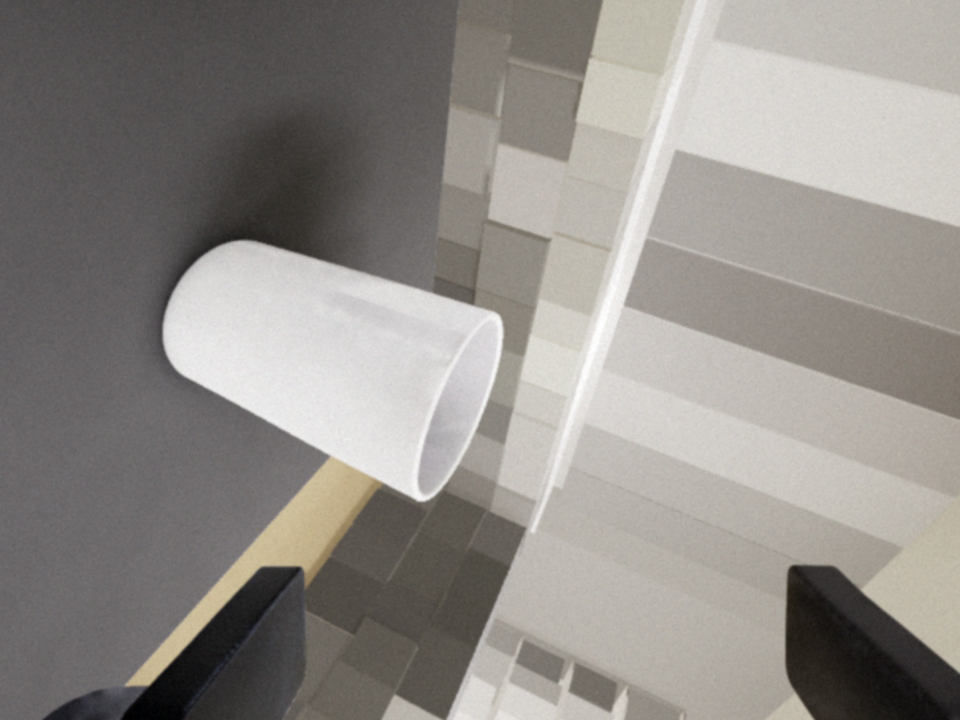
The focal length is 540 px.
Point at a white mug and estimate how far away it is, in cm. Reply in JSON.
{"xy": [429, 358], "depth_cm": 19.6}
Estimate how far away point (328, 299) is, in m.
0.213
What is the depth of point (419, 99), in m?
0.362
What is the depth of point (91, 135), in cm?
17.4
